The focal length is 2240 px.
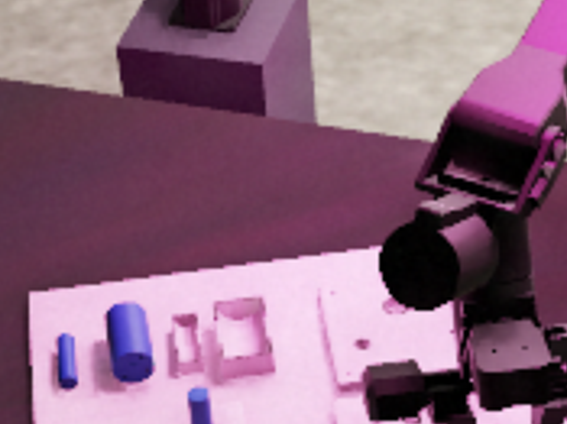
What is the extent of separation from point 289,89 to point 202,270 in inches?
14.24

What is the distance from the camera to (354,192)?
185.0 cm

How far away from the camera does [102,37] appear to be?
3392mm

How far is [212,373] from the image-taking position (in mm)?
1684

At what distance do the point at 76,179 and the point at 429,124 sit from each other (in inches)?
52.67

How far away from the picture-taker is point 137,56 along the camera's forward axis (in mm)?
2041

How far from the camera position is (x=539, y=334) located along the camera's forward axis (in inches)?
57.30

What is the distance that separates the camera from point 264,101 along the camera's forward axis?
2.03 metres

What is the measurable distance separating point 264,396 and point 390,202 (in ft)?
0.82

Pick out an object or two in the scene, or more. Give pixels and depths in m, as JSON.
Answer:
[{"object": "large blue cylinder", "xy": [131, 370], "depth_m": 1.672}]

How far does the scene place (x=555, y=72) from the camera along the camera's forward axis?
4.822 ft

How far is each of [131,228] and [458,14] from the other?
162.0 centimetres

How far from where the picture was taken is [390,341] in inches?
66.32

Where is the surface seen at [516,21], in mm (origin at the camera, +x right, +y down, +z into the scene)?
(351, -287, 3352)

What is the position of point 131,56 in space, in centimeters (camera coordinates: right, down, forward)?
(-13.9, -14.2, 204.4)
